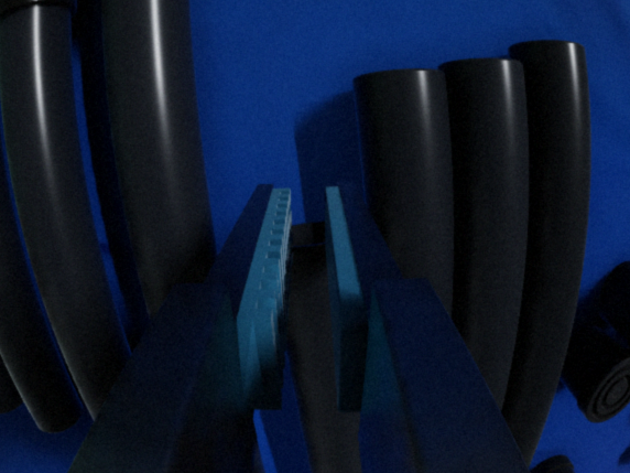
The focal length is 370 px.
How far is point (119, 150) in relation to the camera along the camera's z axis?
0.277 feet

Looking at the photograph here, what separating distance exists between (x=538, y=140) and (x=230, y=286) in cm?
9.2

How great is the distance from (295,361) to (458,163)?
7.3 centimetres

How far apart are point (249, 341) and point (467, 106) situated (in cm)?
7.9

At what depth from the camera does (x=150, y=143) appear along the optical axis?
8.3 cm

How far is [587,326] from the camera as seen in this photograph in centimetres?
12.9

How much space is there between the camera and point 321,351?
0.332 ft

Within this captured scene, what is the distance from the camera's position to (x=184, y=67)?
3.33 inches

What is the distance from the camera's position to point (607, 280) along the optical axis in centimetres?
12.2

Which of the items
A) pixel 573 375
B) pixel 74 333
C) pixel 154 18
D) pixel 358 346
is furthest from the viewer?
pixel 573 375

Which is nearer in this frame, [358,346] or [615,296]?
[358,346]

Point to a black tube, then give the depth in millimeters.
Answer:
(52, 142), 86 millimeters

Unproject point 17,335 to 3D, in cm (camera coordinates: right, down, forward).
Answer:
(-11.0, 3.6, 10.4)

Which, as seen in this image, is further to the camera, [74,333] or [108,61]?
[74,333]

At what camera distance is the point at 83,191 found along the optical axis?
0.10m

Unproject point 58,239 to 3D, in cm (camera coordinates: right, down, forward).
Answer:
(-7.5, 0.0, 9.2)

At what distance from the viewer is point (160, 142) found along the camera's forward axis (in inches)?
3.29

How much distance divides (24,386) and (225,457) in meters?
0.14
